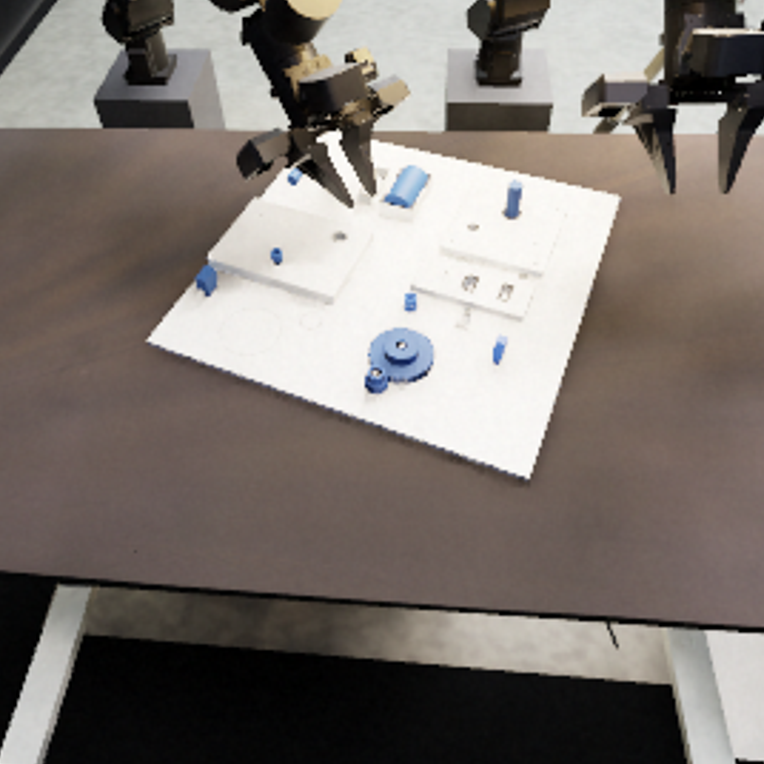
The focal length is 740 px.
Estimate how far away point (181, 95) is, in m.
1.049
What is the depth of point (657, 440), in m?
0.636
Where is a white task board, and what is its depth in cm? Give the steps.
Position in the image: (334, 320)
Edge pixels: (231, 225), (572, 339)
Size in pixels = sqrt((572 - 231)**2 + (339 - 225)**2) = 360 px
True size ~ 37.8 cm
Depth = focal length * true size / size in pixels = 740 * 37.8 / 360 = 77.7 cm
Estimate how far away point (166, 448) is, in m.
0.656
